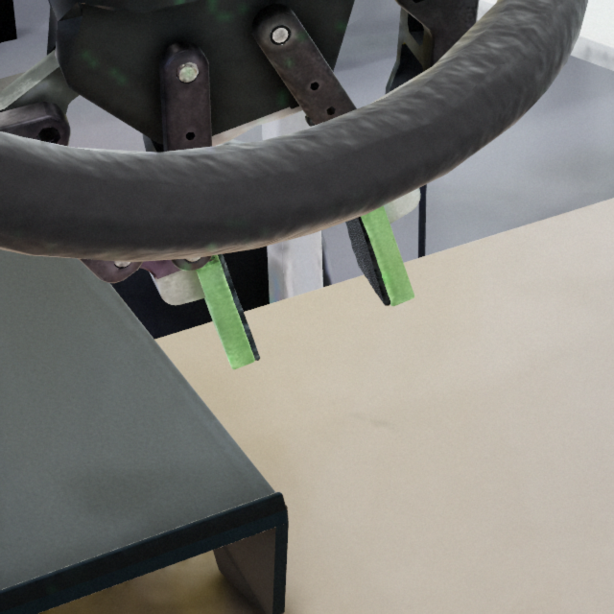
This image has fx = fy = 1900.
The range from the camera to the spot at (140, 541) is 667 mm.
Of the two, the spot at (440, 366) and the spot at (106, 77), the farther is the spot at (440, 366).
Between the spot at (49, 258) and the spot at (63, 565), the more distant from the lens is the spot at (49, 258).
